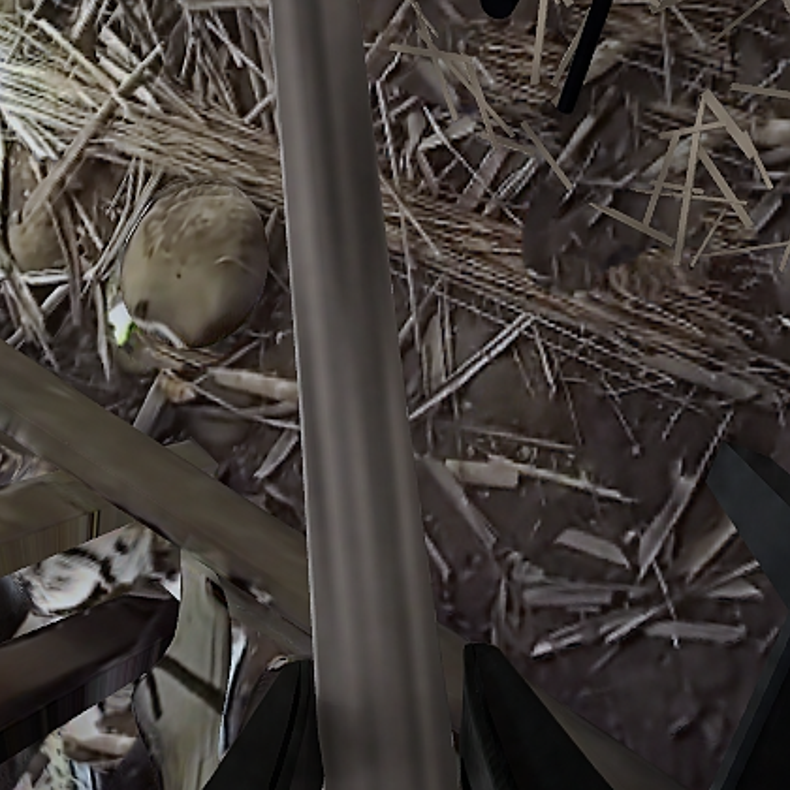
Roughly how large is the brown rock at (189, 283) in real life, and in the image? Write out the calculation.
Actual size ≈ 17.6 cm
Edge pixels: (177, 347), (211, 178)
Size in pixels = √((211 - 177)² + (347 - 178)²) = 172 px
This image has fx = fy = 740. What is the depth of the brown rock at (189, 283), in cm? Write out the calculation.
Depth = focal length × actual size / size in pixels = 740 × 17.6 / 172 = 75.7 cm
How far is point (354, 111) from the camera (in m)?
0.083
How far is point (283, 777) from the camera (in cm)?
6.5
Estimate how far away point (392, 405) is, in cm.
8.2
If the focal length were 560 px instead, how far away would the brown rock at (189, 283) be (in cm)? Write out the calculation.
Depth = focal length × actual size / size in pixels = 560 × 17.6 / 172 = 57.3 cm
